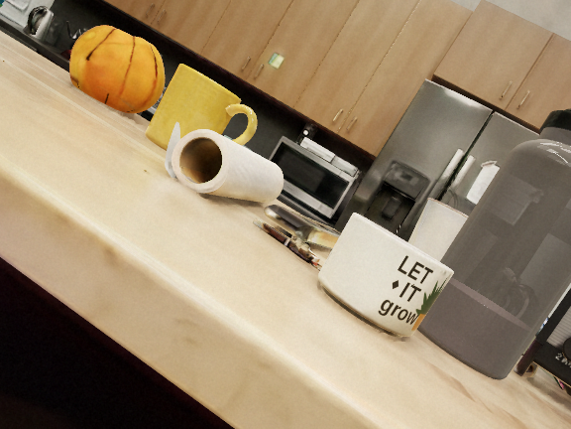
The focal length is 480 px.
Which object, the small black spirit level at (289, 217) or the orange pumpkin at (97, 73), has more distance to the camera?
The orange pumpkin.

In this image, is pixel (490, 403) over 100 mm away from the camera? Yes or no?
Yes.

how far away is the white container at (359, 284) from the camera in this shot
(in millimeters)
302 mm.

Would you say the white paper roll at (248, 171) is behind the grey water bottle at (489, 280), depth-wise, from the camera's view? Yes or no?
Yes.

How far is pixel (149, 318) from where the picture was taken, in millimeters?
198 mm.

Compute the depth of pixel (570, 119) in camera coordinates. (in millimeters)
355 mm.

